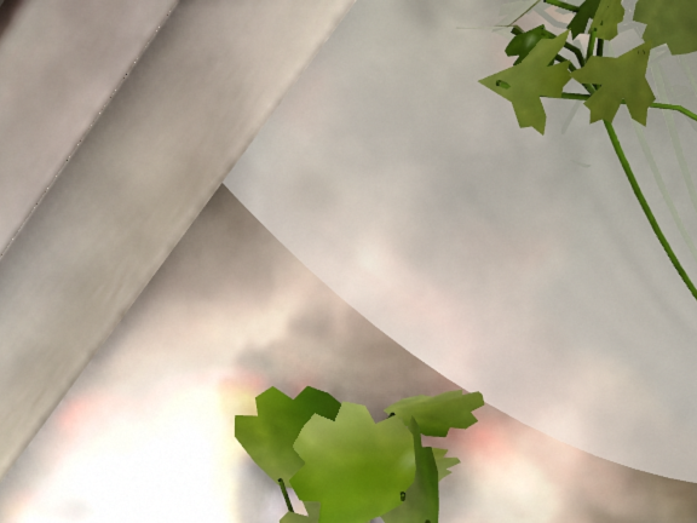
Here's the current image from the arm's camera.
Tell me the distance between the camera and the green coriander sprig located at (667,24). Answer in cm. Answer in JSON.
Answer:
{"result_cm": 13.4}
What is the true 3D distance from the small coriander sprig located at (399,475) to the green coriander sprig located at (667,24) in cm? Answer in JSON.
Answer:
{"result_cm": 7.6}
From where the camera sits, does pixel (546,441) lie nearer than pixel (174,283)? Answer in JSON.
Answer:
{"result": false}
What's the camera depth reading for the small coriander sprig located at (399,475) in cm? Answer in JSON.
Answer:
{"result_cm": 15.6}
